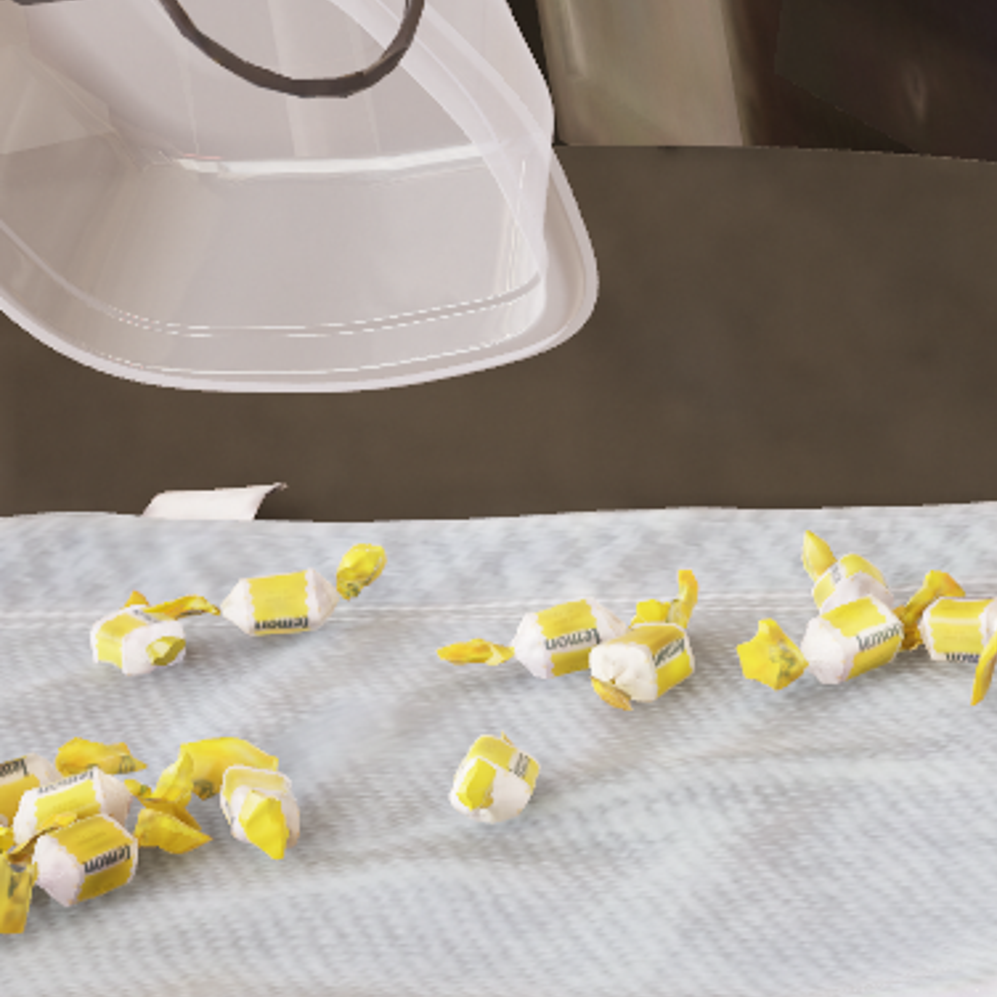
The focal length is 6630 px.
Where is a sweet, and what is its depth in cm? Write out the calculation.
Pixel: (855, 650)
Edges: (845, 604), (865, 673)
Size in the image = sqrt((865 - 845)**2 + (673 - 604)**2) = 72 px
Real size ~ 1.6 cm
Depth = focal length * real size / size in the image = 6630 * 1.6 / 72 = 147.3 cm
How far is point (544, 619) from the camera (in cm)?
147.6
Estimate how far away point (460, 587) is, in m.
1.563
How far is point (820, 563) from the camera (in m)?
1.501
